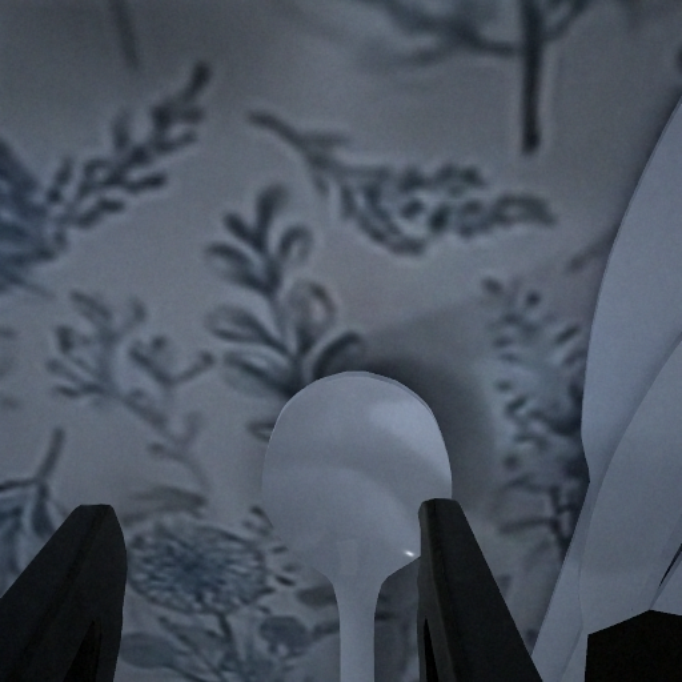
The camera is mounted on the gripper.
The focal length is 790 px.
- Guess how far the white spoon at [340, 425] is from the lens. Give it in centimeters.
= 13
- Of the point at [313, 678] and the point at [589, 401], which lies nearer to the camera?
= point at [589, 401]
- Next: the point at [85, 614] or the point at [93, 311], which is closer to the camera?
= point at [85, 614]
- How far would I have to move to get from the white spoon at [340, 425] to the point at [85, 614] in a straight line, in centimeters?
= 5
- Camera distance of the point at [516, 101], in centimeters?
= 10
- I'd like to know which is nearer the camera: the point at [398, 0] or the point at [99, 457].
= point at [398, 0]
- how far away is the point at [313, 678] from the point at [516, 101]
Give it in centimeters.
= 14
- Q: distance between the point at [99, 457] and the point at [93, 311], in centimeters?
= 3
